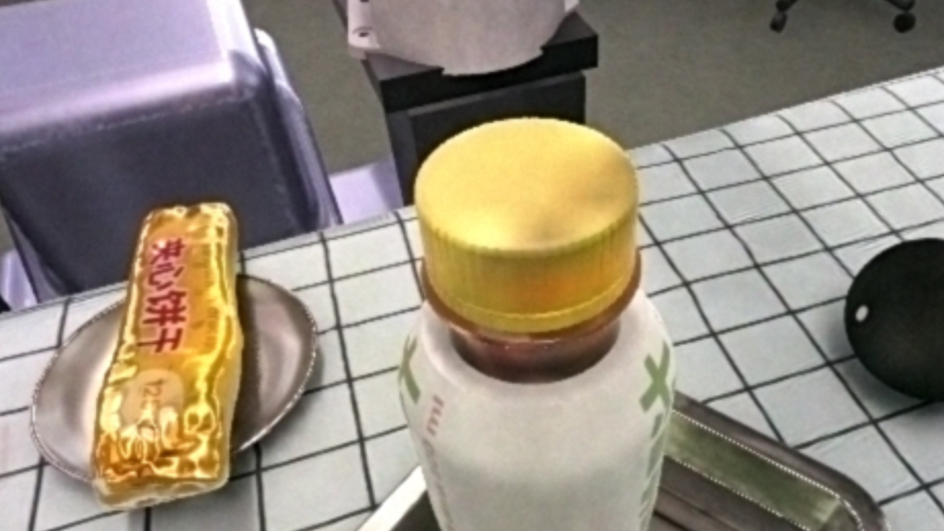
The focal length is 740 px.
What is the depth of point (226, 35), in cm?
56.3
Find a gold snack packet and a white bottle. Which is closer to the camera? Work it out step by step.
Gold snack packet: pixel (164, 320), depth: about 31.7 cm
White bottle: pixel (537, 474), depth: about 14.1 cm
Comparison: 14.1 < 31.7
Answer: white bottle
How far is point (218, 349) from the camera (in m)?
0.306
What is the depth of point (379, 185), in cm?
106.5
